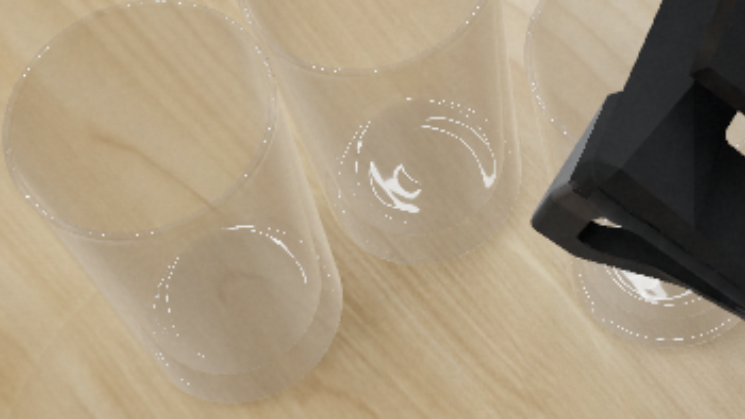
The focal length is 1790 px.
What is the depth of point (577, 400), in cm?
47.5
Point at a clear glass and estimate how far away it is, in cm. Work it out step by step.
Pixel: (175, 162)
Edges: (87, 278), (286, 121)
Size in the image = √((286 − 87)² + (278 − 121)²) = 253 px
True size ≈ 6.0 cm
Distance = focal length × true size / size in the image = 1790 × 6.0 / 253 = 42.5 cm
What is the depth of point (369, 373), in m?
0.483
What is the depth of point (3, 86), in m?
0.537
